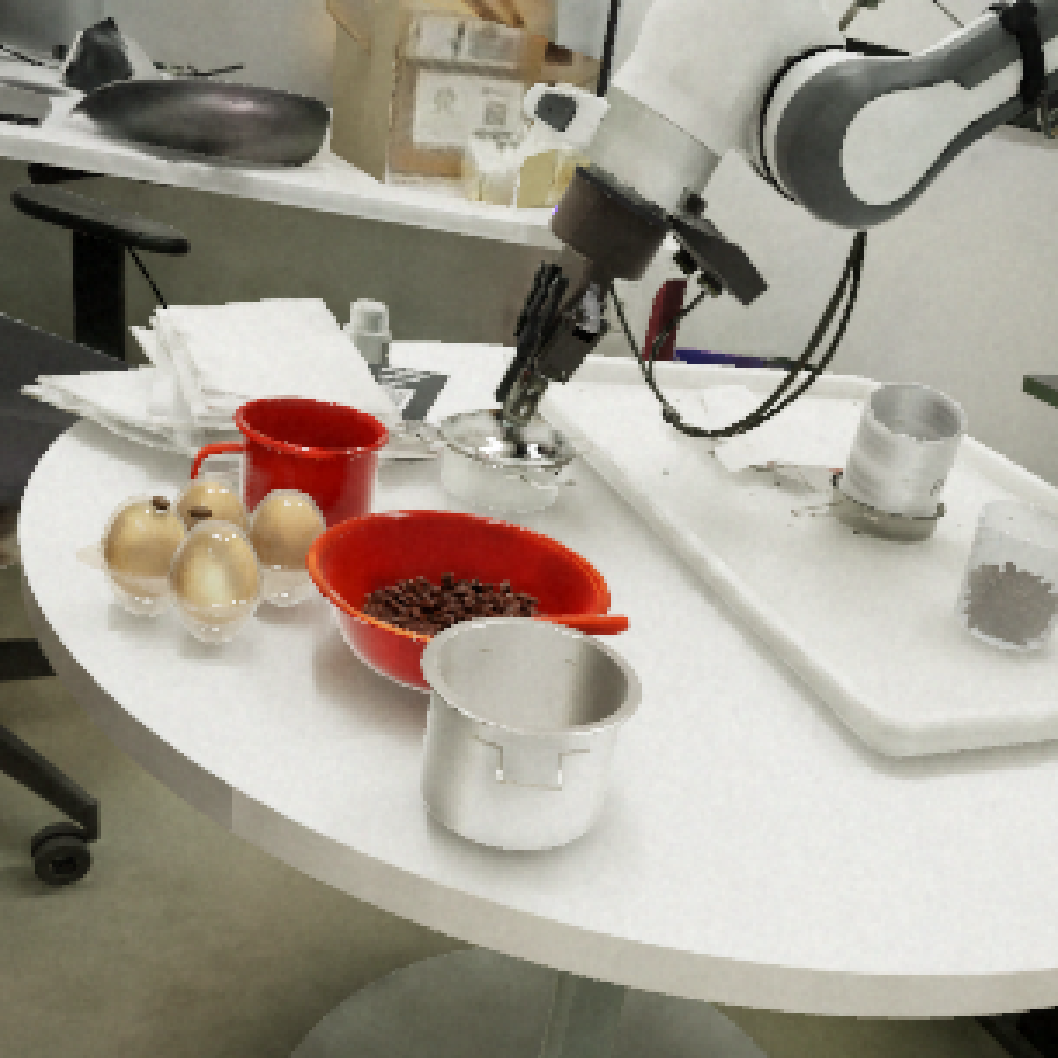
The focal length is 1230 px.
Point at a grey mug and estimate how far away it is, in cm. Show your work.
Location: (914, 424)
Edge pixels: (884, 509), (925, 385)
Apparent size = sqrt((925 - 884)^2 + (509 - 385)^2) = 131 px
Actual size ≈ 10.8 cm
Distance from the camera = focal length * actual size / apparent size = 1230 * 10.8 / 131 = 101.4 cm
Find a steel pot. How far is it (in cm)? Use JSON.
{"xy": [549, 747], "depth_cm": 53.3}
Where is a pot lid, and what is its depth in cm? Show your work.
Location: (490, 438)
Edge pixels: (451, 416), (565, 454)
Apparent size = sqrt((565 - 451)^2 + (454 - 416)^2) = 120 px
Actual size ≈ 8.9 cm
Distance from the camera = focal length * actual size / apparent size = 1230 * 8.9 / 120 = 91.2 cm
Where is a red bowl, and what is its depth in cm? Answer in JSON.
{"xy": [504, 556], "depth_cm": 74.0}
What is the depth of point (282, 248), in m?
2.457
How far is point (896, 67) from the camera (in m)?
0.743
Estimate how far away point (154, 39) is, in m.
2.210
